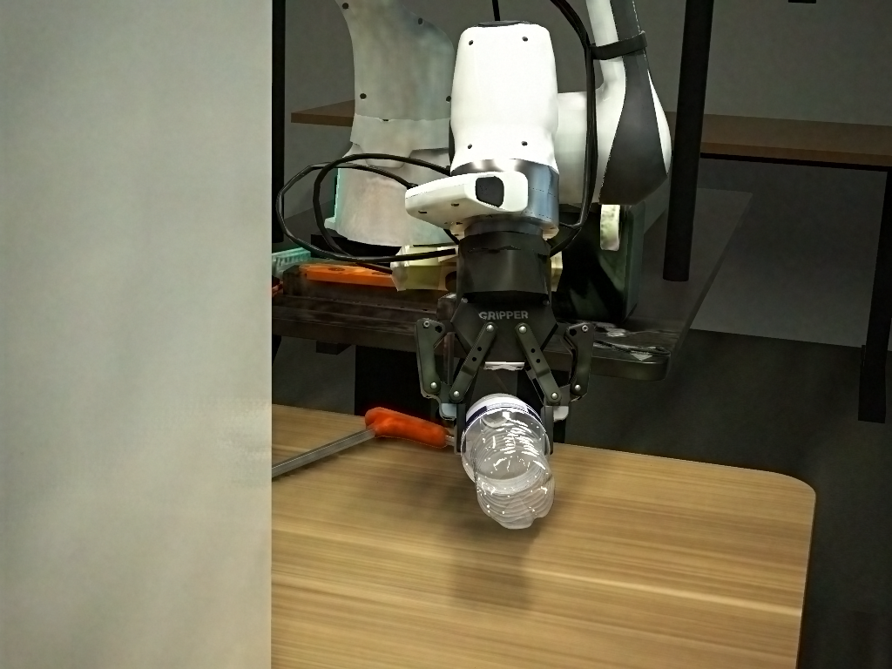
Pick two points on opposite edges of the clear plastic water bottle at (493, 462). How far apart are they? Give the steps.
Physical size ≈ 6.6 cm
Edge pixels: (463, 467), (549, 455)
Size in the image = sqrt((549 - 463)^2 + (467 - 455)^2) = 87 px
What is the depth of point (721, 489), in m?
1.16
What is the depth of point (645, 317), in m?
1.43
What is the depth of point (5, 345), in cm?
50.7
